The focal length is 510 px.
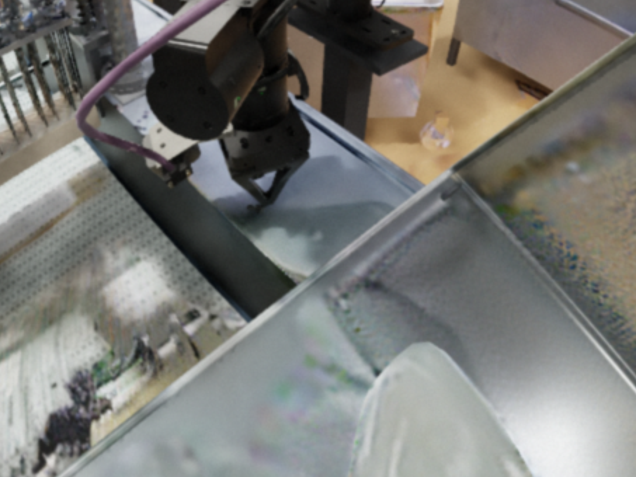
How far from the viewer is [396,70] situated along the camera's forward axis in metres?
1.697

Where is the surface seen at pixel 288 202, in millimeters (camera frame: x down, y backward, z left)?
(-35, -511, 29)

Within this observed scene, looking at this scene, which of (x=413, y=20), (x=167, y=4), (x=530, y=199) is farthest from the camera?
(x=413, y=20)

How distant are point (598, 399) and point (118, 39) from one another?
2.123 feet

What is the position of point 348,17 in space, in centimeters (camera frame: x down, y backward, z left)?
(-30.2, -65.9, -3.7)

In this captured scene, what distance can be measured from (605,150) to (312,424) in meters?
0.278

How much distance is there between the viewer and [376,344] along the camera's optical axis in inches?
14.41

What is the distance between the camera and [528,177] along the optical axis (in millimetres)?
387

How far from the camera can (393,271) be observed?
39.7 centimetres

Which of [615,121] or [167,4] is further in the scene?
[167,4]

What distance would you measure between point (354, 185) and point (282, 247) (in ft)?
0.351

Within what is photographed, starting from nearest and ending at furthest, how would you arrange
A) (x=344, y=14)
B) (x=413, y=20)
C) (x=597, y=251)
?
(x=597, y=251), (x=344, y=14), (x=413, y=20)

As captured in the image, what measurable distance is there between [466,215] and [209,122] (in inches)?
9.59

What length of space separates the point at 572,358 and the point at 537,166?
16.6 cm

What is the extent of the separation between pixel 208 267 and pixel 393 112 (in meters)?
1.381

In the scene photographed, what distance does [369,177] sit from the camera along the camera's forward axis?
0.536m

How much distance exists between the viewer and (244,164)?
1.283ft

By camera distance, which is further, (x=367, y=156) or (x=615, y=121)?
(x=367, y=156)

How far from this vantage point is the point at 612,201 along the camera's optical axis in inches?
13.09

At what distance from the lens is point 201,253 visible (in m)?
0.636

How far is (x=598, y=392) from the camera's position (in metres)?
0.378

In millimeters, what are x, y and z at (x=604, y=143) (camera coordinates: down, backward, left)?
(-67, -316, -198)

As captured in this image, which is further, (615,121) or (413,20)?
(413,20)
